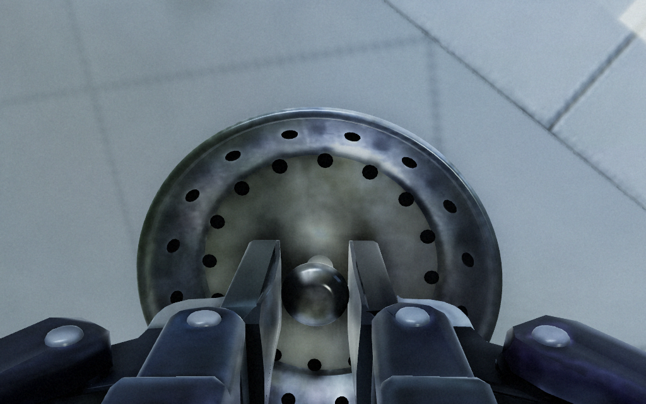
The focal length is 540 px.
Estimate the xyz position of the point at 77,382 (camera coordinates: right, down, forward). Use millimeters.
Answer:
(-32, 24, 71)

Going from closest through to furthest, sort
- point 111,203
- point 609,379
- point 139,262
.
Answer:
1. point 609,379
2. point 139,262
3. point 111,203

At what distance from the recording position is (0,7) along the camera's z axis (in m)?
0.174

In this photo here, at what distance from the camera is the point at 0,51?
17.8cm

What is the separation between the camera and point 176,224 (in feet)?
0.394

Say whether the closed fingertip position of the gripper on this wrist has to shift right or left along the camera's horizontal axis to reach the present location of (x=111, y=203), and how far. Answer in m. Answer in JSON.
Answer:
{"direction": "left", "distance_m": 0.073}

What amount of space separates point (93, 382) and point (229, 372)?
0.069 feet

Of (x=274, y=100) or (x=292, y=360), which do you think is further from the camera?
(x=274, y=100)

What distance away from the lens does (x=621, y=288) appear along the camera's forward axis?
17.5cm

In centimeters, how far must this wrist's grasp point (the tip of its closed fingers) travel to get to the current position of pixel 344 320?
1.4

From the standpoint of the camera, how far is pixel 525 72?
0.158 metres

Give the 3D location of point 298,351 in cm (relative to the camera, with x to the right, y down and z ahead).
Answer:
(-0.6, 3.7, 13.5)

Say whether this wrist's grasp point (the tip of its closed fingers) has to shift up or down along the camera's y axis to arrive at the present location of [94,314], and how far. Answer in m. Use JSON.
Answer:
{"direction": "down", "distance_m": 0.024}

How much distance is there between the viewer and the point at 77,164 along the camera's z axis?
188mm

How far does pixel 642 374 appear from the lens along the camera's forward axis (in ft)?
0.215

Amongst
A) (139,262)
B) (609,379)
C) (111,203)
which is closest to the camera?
(609,379)

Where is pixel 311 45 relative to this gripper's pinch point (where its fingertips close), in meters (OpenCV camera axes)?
(-0.002, -0.066, 0.038)

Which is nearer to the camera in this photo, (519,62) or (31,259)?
(519,62)

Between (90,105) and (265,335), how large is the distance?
12.4 centimetres

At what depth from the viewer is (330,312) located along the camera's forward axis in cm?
11.3

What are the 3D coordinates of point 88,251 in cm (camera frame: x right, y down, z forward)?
(-8.6, 1.8, 19.8)

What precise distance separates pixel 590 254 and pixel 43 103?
187mm

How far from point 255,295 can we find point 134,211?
112 millimetres

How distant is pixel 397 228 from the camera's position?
123 millimetres

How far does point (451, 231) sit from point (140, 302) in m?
0.070

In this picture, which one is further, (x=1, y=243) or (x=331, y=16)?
(x=1, y=243)
